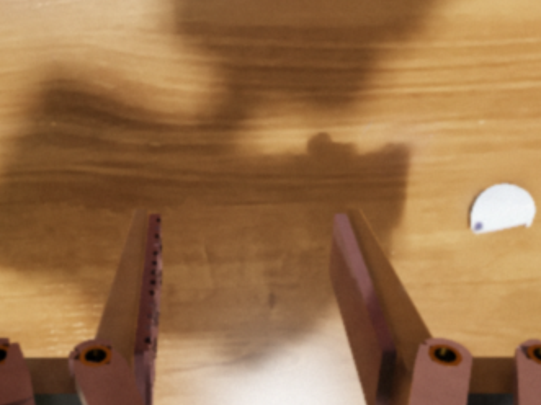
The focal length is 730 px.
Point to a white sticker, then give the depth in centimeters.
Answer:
[499, 206], 28.5 centimeters

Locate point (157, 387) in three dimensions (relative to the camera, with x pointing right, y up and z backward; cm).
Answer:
(-5.0, -8.2, -32.1)

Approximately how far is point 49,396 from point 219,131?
0.491ft

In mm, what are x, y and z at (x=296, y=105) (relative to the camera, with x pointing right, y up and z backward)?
(9, 35, -263)

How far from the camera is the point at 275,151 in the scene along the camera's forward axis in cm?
27.1

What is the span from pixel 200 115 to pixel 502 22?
108 mm

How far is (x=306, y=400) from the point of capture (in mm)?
332

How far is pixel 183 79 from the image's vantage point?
10.02 inches

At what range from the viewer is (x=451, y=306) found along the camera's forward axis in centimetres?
31.3

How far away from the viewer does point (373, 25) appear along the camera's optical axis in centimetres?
25.2

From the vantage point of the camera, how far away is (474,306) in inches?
12.35

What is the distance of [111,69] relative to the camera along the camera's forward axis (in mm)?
250

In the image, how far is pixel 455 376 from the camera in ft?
0.442
